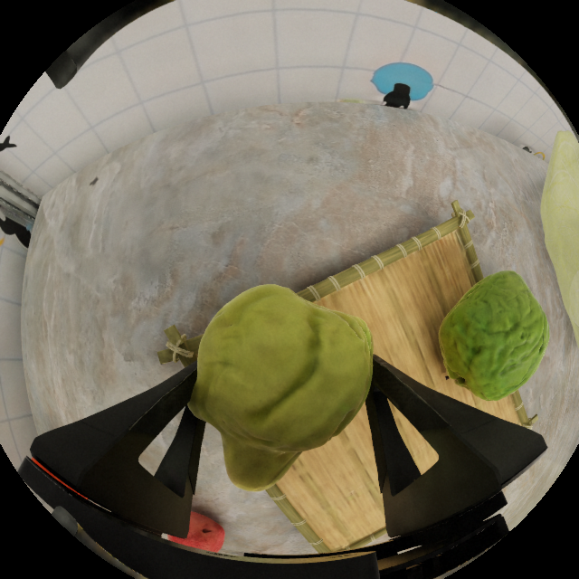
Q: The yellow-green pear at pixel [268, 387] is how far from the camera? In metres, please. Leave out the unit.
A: 0.052
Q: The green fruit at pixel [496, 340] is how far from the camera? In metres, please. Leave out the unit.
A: 0.073
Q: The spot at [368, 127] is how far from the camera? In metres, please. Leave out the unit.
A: 0.174
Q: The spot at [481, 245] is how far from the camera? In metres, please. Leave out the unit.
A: 0.152
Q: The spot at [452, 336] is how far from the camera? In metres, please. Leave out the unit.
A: 0.097
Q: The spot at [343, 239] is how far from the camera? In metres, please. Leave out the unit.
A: 0.150
